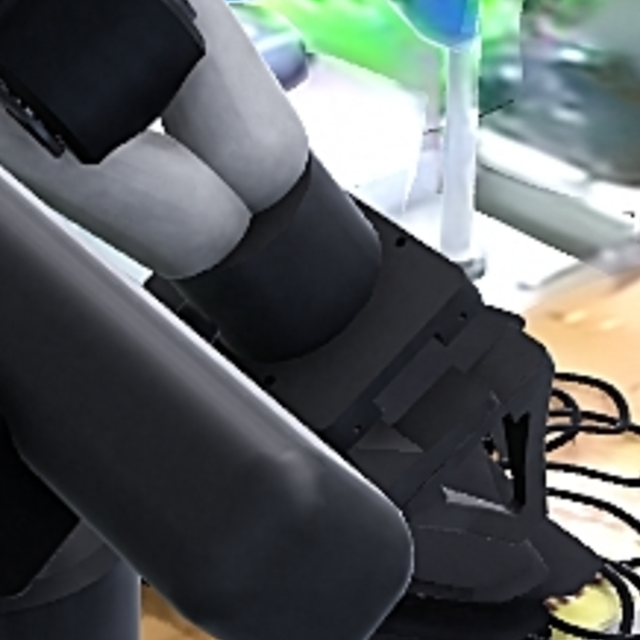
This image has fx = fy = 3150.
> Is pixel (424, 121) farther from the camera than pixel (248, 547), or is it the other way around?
Pixel (424, 121).
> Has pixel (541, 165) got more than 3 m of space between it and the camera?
No.
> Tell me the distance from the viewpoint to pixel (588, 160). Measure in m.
1.64 m.
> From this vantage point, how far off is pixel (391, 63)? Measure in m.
1.70 m.
